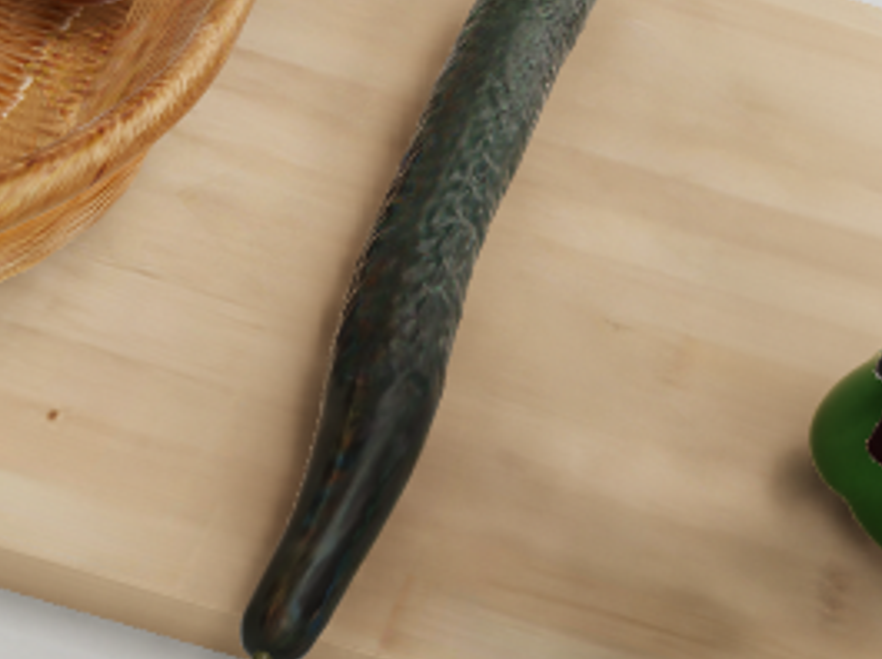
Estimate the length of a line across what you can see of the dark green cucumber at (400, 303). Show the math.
Actual size ≈ 3.4 cm
Opposite edges: (349, 283), (458, 325)
Size in the image = sqrt((458 - 349)^2 + (325 - 283)^2) = 117 px
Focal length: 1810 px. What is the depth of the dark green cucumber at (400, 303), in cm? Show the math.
Depth = focal length * actual size / size in the image = 1810 * 3.4 / 117 = 52.6 cm
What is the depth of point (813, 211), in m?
0.63
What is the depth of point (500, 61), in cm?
59.9
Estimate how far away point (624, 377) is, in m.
0.56
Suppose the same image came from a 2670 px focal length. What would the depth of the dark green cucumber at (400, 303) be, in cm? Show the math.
Depth = focal length * actual size / size in the image = 2670 * 3.4 / 117 = 77.6 cm
